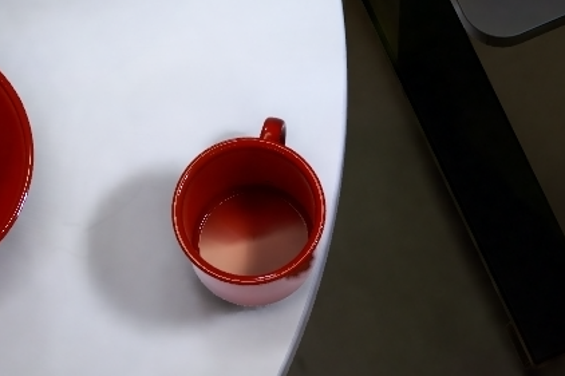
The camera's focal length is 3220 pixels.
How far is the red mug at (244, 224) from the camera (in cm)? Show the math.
True size: about 9.0 cm
Opposite edges: (186, 254), (321, 185)
Size in the image = sqrt((321 - 186)^2 + (254 - 185)^2) = 152 px
Depth = focal length * true size / size in the image = 3220 * 9.0 / 152 = 190.7 cm
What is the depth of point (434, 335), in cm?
272.0
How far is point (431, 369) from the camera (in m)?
2.710
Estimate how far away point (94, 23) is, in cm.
204.0
